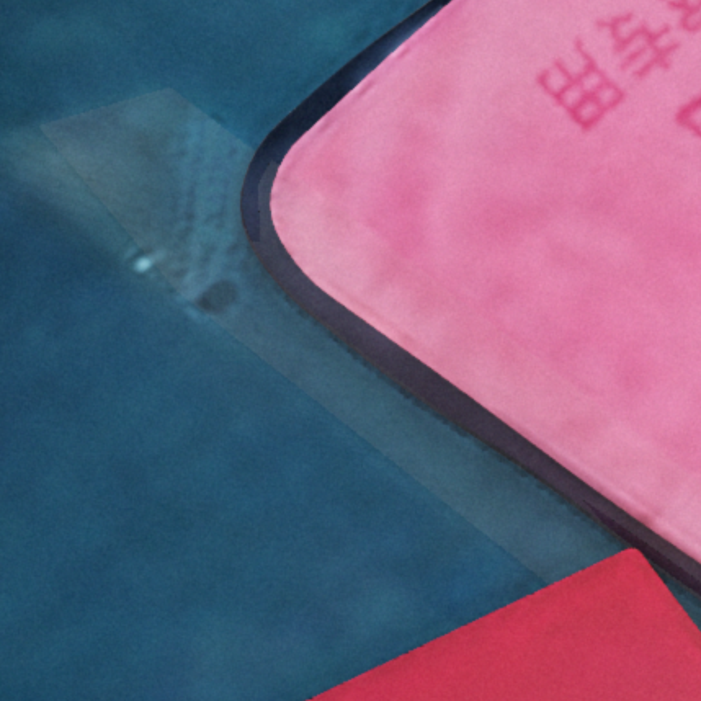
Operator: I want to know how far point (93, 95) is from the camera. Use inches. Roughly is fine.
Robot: 40
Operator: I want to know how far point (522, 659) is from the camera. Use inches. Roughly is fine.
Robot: 34
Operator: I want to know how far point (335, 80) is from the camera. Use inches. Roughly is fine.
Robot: 39
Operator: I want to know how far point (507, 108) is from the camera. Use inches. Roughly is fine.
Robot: 39
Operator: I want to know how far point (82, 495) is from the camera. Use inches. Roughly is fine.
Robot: 36
